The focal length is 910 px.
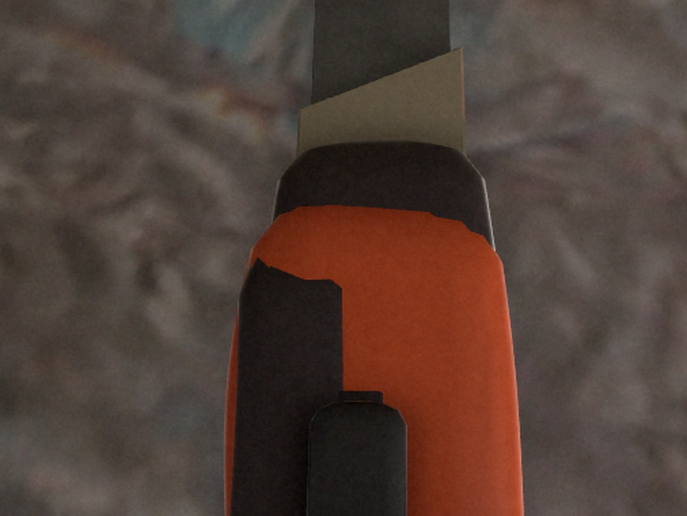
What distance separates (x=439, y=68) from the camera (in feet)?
0.383

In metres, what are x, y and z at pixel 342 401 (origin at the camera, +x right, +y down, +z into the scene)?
(0.000, 0.015, 0.095)

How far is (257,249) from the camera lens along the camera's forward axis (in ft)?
0.342

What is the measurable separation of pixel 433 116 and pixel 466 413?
0.128 ft

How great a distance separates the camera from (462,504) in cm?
9.1

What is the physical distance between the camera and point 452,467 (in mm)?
93

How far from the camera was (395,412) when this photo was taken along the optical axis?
0.305 ft

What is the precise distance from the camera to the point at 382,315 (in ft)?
0.324

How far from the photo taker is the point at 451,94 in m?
0.115

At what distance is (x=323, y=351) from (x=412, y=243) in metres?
0.016

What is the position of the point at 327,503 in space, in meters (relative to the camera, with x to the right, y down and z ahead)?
(-0.002, 0.024, 0.089)

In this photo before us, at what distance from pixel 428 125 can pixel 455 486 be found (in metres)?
0.045

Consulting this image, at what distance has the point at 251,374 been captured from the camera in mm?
97

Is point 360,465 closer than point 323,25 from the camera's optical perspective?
Yes

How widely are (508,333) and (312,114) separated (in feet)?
0.122

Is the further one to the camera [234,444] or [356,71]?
[356,71]

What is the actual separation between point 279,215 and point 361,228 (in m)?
0.010

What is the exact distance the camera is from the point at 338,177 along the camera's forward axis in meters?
0.107

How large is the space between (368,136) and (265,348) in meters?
0.032

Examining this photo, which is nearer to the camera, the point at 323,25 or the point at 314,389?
the point at 314,389

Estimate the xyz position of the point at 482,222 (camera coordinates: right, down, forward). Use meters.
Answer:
(0.016, -0.004, 0.105)
